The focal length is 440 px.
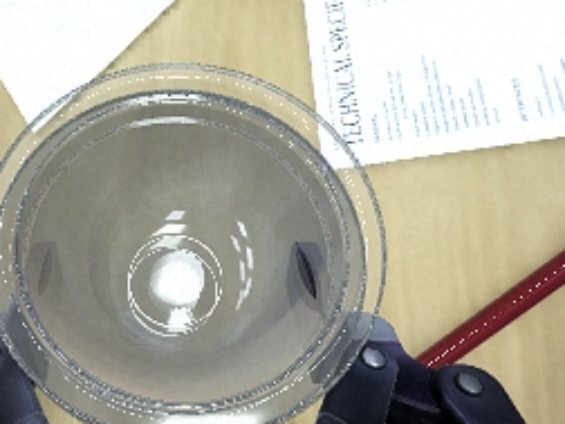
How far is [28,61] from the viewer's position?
35.9 centimetres

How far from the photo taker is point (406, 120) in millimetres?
297

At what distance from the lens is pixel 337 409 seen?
3.84 inches

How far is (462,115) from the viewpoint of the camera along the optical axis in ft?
0.961

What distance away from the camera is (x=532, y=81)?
0.958 feet

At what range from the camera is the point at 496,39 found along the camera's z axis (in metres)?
0.301

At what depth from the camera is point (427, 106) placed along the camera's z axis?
0.297 meters

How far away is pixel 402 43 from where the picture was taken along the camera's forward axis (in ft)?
1.013

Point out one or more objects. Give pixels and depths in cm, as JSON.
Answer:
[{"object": "clear tub", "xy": [158, 232], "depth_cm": 15.5}, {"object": "red stick", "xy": [480, 330], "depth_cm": 25.5}]
